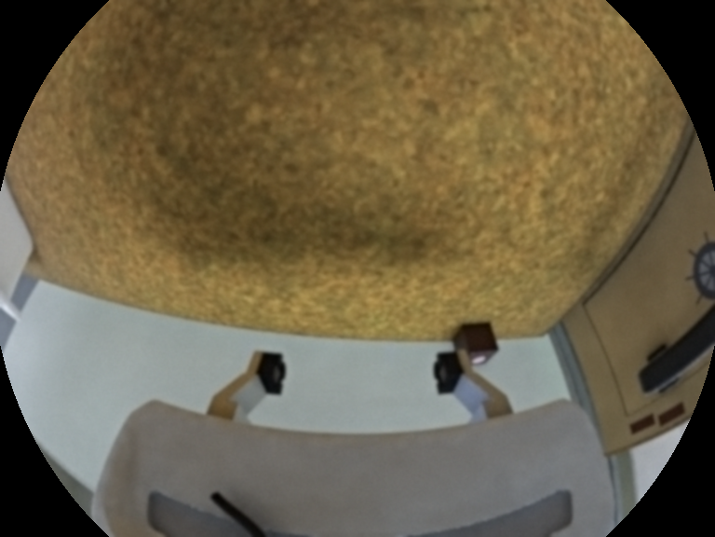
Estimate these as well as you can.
Q: I'm trying to tell which is farther from the camera, the dark block at 478,334 or point 441,54.
A: I think the dark block at 478,334.
Q: How much extra distance from the camera does point 201,254 have compared with point 321,465 (inches)?
A: Depth difference is 4.0 inches.
Q: Point 345,313 is how far from the camera (inches)?
A: Depth: 8.7 inches.
Q: farther from camera: point 229,326 or point 289,162?
A: Looks like point 229,326.
Q: How far away from the viewer does point 218,427 sit (inches)?
A: Somewhere near 2.8 inches.
